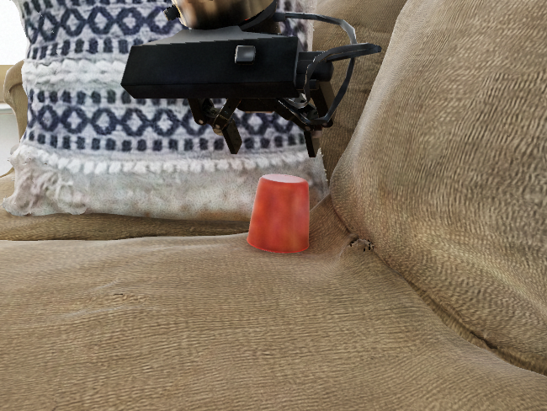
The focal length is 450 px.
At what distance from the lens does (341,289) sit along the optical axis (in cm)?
43.2

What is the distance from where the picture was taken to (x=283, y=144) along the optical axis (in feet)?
2.181

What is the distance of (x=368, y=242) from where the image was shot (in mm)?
523

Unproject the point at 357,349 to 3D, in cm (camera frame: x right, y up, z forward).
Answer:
(6.3, -10.8, 34.2)

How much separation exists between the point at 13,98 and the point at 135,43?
620mm

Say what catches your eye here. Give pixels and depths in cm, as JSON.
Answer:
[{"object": "red cup", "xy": [280, 201], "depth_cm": 52.1}]

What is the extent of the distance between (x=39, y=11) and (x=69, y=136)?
7.00 inches

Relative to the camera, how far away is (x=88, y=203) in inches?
25.35

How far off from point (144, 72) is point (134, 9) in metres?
0.327

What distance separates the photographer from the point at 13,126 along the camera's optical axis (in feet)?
4.936

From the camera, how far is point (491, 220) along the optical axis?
347mm

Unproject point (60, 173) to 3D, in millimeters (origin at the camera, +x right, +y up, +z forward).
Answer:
(-301, 46, 642)

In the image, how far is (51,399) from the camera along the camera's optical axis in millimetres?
284

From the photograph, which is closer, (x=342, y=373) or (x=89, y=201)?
(x=342, y=373)

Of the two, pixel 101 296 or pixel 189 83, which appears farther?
pixel 101 296

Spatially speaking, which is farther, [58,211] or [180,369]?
[58,211]

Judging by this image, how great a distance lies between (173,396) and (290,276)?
199 millimetres

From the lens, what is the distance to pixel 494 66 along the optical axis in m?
0.372
